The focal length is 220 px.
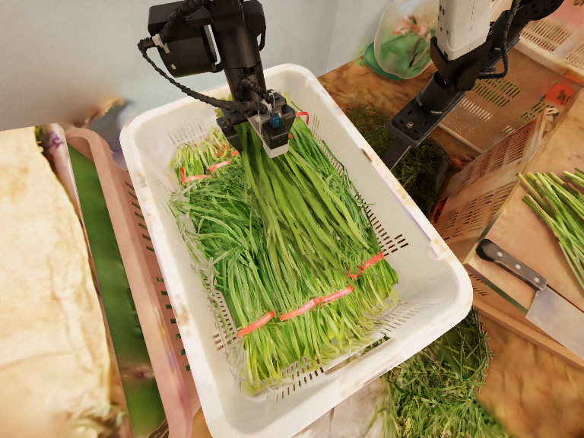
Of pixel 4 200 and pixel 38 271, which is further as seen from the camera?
pixel 4 200

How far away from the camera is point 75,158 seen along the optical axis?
0.46m

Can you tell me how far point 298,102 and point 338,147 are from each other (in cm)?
20.5

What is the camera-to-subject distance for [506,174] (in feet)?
1.75

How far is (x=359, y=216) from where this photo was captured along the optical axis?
520 mm

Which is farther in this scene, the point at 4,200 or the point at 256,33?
the point at 4,200

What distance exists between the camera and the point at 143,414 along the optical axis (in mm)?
318

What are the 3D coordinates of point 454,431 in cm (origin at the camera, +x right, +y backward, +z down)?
(43.3, -57.7, 56.7)

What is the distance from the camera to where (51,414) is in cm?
26.5

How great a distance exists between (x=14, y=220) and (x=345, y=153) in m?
0.62

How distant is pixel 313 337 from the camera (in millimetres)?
422

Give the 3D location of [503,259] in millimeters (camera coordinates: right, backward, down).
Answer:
(353, -362, 68)

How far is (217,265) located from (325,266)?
0.25 m

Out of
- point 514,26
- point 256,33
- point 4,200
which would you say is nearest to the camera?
point 256,33

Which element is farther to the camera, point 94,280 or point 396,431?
point 396,431

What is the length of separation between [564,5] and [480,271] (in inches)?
45.75

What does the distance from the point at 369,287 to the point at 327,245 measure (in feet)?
0.91

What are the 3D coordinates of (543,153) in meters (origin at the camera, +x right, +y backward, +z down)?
(0.538, -0.463, -0.139)

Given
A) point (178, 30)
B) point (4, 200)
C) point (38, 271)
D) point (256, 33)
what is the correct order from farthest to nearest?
1. point (4, 200)
2. point (38, 271)
3. point (256, 33)
4. point (178, 30)

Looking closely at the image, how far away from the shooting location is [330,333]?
1.407ft

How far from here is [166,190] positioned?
52.1cm

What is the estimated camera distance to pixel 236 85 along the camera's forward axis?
0.32 meters

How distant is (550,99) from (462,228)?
538 millimetres
